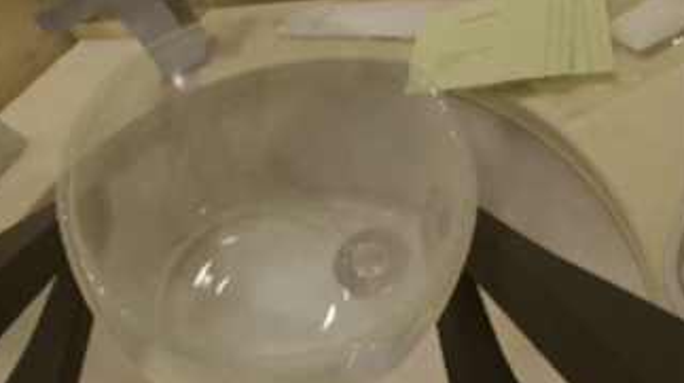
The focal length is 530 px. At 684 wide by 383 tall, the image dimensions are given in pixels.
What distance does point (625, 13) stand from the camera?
28.4cm

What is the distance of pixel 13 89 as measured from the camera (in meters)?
0.63

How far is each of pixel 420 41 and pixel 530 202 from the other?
119 mm

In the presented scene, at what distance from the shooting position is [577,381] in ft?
0.24

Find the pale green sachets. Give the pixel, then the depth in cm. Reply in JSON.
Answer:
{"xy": [598, 49], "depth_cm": 27.4}

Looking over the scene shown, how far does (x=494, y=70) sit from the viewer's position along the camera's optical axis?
0.944 feet

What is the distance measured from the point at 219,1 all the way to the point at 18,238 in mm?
508

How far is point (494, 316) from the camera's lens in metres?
0.38

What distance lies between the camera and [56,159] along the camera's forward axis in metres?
0.46

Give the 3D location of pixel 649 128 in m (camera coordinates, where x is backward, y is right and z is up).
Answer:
(-0.247, 0.126, 0.029)

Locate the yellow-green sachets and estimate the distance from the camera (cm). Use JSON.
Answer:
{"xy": [545, 15], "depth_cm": 29.1}

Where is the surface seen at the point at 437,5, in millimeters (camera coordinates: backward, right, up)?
(-354, 60, 125)

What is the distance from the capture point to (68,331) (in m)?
0.10

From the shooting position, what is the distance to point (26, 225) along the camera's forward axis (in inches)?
3.15

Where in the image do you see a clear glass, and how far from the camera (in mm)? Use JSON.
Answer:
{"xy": [210, 216], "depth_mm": 144}

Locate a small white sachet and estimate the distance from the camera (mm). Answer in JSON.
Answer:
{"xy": [638, 28], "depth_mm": 273}
